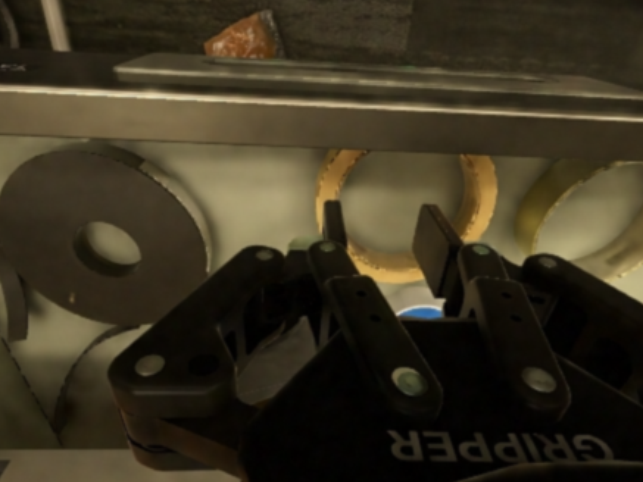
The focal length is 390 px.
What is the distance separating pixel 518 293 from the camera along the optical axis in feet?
0.311

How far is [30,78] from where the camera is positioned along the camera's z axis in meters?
0.140

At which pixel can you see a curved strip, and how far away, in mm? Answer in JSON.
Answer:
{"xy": [15, 290], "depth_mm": 251}

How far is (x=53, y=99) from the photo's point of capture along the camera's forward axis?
5.27 inches

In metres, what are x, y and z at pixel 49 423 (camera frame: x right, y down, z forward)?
(-0.239, 0.162, 0.326)

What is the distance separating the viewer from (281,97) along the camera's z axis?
0.455ft

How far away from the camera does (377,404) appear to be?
67 mm

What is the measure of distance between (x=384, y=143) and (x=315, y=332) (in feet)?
0.241

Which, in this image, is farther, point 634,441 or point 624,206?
point 624,206

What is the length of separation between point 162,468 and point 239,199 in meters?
0.175

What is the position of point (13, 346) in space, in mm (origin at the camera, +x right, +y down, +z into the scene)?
(-229, 79, 282)

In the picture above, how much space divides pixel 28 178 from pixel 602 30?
3.841 feet

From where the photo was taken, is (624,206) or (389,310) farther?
(624,206)

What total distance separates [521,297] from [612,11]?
115.6 centimetres

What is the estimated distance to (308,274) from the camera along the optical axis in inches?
4.53

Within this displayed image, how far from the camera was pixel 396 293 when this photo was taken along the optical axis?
273mm

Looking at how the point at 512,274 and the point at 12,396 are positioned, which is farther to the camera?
the point at 12,396

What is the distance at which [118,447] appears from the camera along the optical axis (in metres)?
0.349
